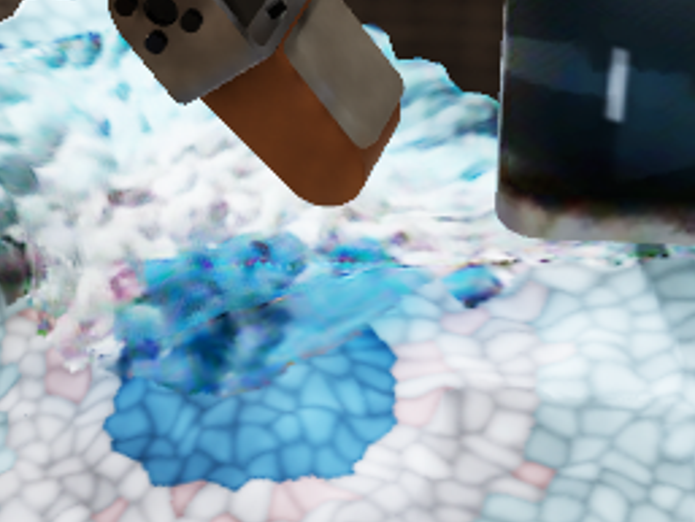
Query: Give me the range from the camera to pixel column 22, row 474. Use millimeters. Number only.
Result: 670
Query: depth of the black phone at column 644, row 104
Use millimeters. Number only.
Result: 647
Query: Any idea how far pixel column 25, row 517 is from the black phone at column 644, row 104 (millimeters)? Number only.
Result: 135
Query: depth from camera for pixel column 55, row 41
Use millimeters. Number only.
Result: 773
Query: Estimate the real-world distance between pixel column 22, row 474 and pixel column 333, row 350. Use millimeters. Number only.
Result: 69
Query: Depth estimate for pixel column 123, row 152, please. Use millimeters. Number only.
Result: 747
